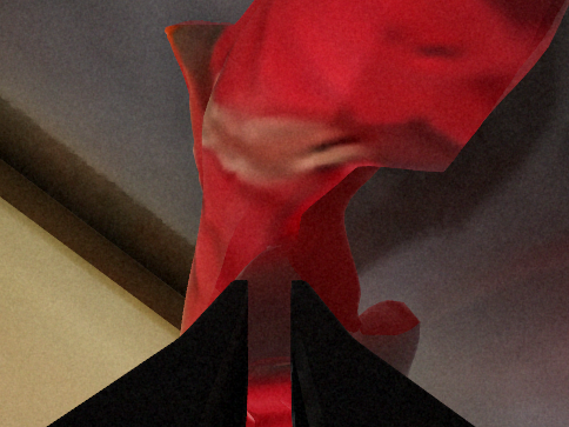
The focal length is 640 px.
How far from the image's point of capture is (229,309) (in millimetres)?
104

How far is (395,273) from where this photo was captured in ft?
0.781

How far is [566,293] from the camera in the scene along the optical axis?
0.770 feet

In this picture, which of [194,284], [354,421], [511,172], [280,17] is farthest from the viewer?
[511,172]

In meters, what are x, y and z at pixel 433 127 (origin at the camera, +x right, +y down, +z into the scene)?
(0.031, -0.018, 0.135)

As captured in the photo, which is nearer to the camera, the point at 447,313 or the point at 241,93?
the point at 241,93

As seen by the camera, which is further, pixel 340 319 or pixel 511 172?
pixel 511 172

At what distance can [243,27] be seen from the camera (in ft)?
0.518

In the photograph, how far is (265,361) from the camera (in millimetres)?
126

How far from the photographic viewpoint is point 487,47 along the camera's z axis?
4.93 inches

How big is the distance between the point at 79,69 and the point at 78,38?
1.1 cm

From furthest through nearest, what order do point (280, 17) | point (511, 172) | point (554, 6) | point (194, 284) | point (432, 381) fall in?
point (432, 381), point (511, 172), point (194, 284), point (280, 17), point (554, 6)

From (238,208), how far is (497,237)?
117 millimetres

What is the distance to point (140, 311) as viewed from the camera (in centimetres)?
22.6

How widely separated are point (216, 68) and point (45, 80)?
0.287ft

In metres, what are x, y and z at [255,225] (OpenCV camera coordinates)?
(-0.007, 0.003, 0.144)

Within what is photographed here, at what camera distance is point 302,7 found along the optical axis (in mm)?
139

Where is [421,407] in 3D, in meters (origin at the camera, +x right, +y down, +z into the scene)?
(0.015, 0.021, 0.070)

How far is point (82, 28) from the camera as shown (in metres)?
0.220

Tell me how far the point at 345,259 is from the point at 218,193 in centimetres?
4.2

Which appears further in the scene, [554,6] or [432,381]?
[432,381]

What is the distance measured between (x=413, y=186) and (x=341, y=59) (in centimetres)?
10.3

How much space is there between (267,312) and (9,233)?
132 millimetres
